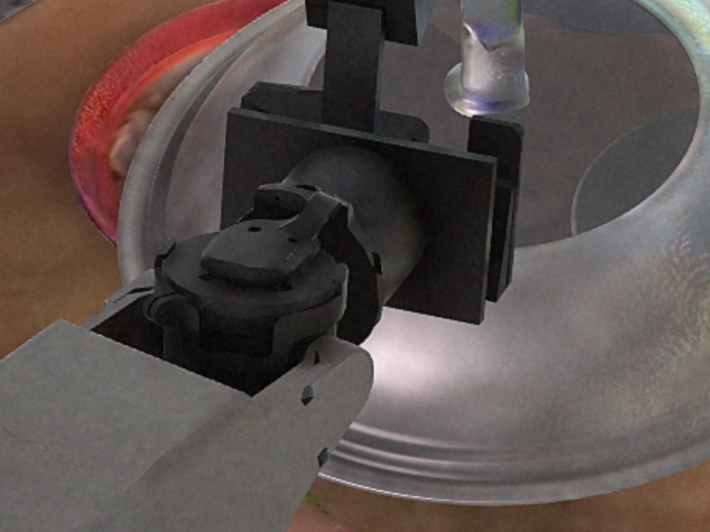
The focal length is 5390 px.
What is the depth value of point (430, 0)? Answer in feet. -> Roughly 6.4 feet.
Give me the range from the camera to point (305, 338). Answer in feet. -> Roughly 6.0 feet.
In this picture, how far from the camera is point (179, 464)? Answer in feet. -> Roughly 5.8 feet.
Work out how far point (555, 437) is from the camera's viewpoint. Answer in feet. -> Roughly 6.9 feet.
How far is point (547, 350) from where the picture was taken? Answer in feet. -> Roughly 6.8 feet.
